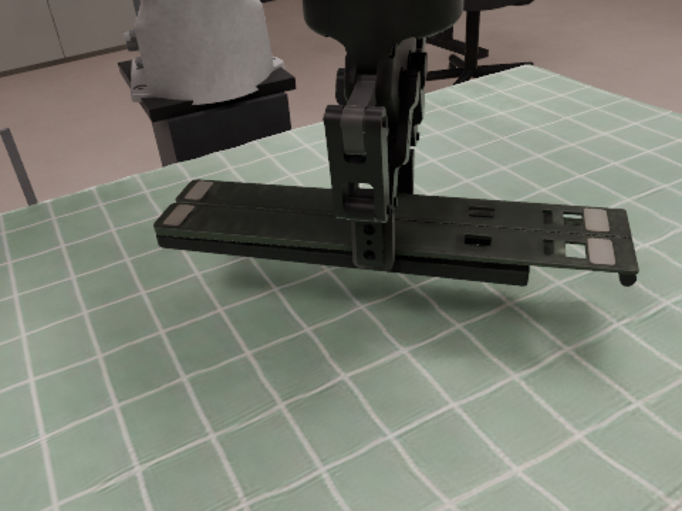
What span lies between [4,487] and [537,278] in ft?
1.060

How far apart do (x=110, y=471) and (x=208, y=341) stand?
0.097 metres

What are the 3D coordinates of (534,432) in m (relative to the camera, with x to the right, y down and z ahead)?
(0.095, 0.087, 0.313)

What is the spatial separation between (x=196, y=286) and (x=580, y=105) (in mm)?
432

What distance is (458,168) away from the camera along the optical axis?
1.790ft

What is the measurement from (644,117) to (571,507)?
17.71 inches

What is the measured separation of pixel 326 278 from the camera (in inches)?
16.77

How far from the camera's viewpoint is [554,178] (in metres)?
0.519

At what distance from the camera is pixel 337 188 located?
288 millimetres

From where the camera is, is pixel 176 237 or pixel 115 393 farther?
pixel 176 237

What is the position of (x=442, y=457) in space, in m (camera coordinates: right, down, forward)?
(0.048, 0.096, 0.302)

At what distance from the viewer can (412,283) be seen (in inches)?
16.40

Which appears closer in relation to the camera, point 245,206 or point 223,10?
point 245,206

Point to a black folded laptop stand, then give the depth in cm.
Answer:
[512, 240], 34.2 cm

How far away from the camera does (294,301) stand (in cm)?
40.8

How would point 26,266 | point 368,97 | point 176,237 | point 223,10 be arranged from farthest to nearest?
point 223,10 → point 26,266 → point 176,237 → point 368,97

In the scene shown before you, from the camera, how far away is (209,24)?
66.6 cm

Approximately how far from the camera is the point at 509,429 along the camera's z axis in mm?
315
